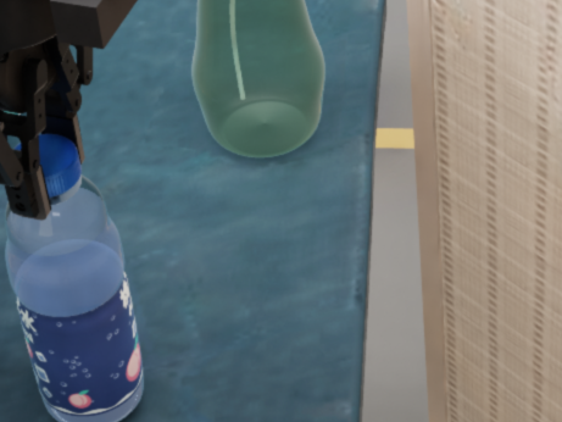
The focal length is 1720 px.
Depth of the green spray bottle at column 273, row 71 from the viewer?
4.0 ft
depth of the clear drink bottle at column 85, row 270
3.3 ft
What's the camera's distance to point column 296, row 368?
3.7 ft
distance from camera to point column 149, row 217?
4.1 ft
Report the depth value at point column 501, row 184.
5.2 ft
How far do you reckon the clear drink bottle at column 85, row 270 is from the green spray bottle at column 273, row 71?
0.9 ft
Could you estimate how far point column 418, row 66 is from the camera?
5.2 ft
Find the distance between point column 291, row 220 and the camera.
4.1 ft
